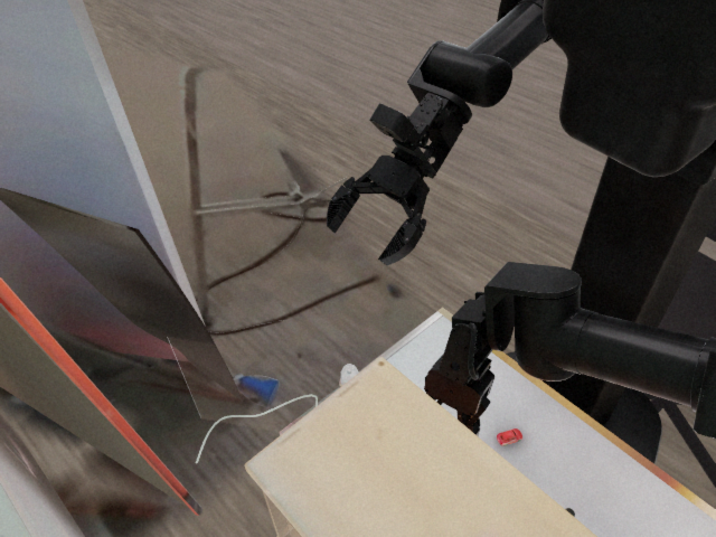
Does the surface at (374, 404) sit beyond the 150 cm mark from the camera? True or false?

false

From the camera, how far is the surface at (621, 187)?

Roughly 94.6 cm from the viewpoint.

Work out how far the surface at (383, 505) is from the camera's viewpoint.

Maybe 64.1 cm.

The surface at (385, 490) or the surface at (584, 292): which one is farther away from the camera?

The surface at (584, 292) sits farther back.

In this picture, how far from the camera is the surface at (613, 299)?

106.8 cm, roughly.

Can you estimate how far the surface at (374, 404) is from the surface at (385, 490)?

approx 11.0 cm

